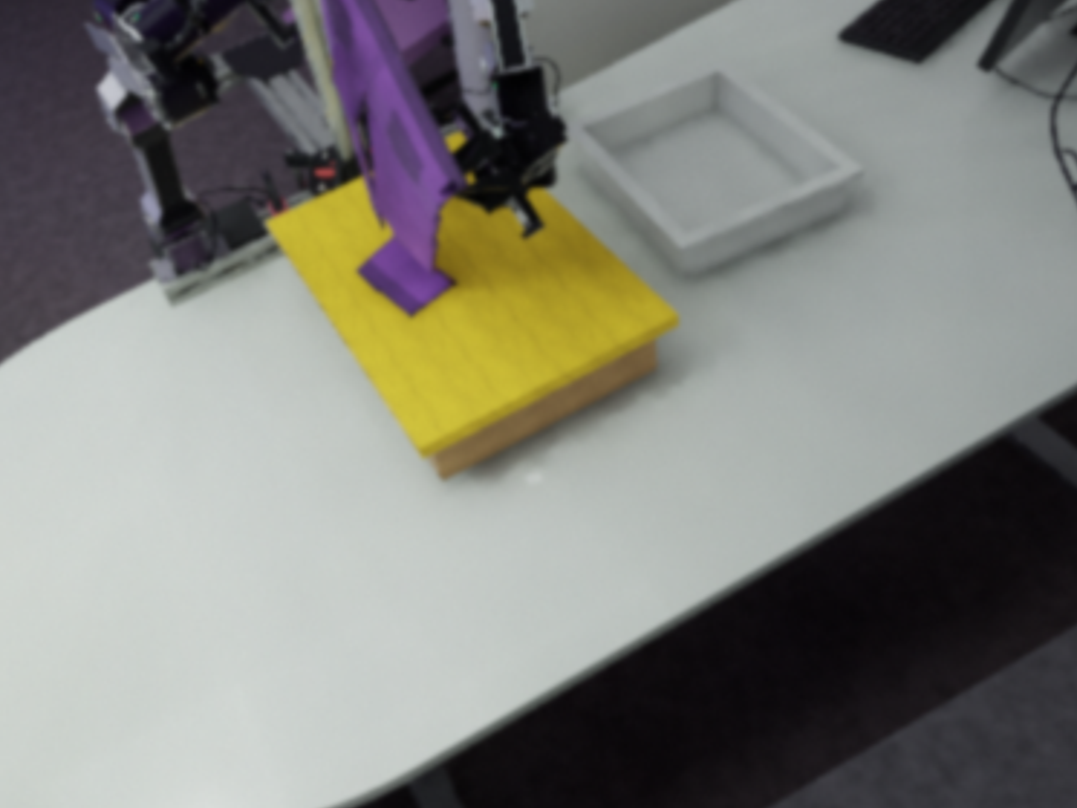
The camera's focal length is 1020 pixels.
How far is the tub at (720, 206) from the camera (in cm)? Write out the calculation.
Actual size ≈ 29.4 cm
Edges: (615, 206), (806, 124)
Size in the image = √((806 - 615)² + (206 - 124)²) = 208 px
Depth = focal length · actual size / size in the image = 1020 · 29.4 / 208 = 144.2 cm
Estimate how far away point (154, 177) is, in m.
1.374
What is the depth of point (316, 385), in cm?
142.8
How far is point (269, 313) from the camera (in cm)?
154.5
